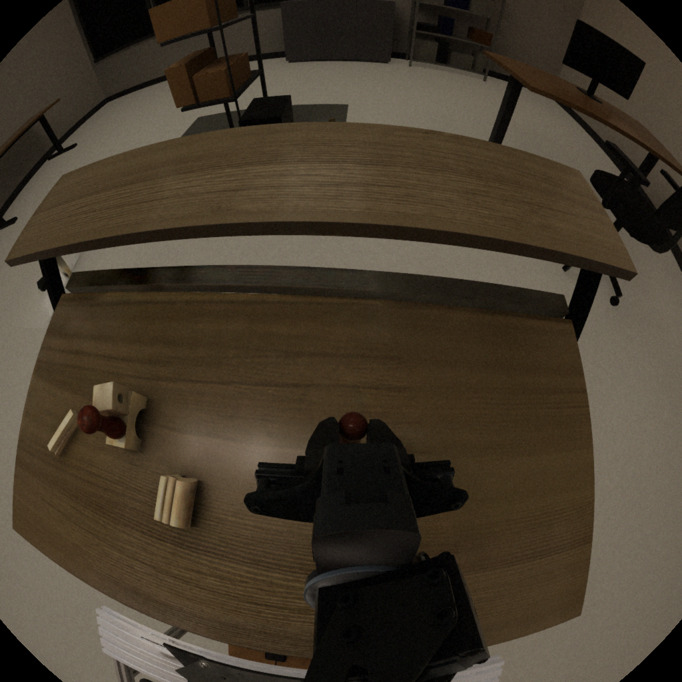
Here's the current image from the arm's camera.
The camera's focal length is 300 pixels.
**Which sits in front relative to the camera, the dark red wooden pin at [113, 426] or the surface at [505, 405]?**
The dark red wooden pin at [113, 426].

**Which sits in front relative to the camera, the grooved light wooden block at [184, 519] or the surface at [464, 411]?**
The grooved light wooden block at [184, 519].

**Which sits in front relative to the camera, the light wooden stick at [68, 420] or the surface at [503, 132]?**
The light wooden stick at [68, 420].

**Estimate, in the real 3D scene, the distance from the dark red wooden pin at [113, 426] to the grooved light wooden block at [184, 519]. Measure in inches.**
4 inches.

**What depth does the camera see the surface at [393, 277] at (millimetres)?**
355 millimetres.

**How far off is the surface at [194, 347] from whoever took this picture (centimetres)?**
32 centimetres.

